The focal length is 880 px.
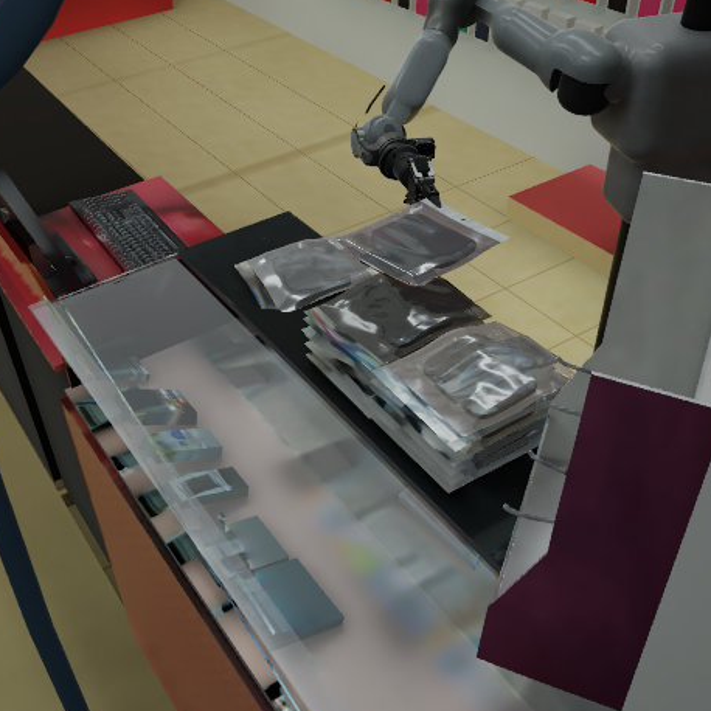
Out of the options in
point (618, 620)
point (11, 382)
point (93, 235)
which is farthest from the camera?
point (11, 382)

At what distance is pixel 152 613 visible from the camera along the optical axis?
5.860ft

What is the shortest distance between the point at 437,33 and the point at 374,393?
33.28 inches

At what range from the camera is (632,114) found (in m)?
1.69

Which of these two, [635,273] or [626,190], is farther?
[626,190]

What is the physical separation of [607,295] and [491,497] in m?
0.98

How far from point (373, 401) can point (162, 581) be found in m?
0.52

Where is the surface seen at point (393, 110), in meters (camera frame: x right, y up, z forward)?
(0.072, 0.473, 1.730)

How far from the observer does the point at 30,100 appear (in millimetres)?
2800

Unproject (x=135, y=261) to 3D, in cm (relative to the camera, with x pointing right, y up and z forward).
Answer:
(-49.4, 21.1, 196.1)

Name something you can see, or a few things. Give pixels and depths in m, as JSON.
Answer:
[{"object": "plastic packet", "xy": [387, 249], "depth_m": 1.380}]

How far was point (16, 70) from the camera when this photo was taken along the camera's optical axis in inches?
16.13

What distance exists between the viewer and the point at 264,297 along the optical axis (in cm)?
161.2

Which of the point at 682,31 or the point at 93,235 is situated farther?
the point at 93,235

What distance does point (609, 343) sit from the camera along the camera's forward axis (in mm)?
1128

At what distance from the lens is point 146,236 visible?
2.05 meters

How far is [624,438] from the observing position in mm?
744

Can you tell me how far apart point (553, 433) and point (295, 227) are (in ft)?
2.58
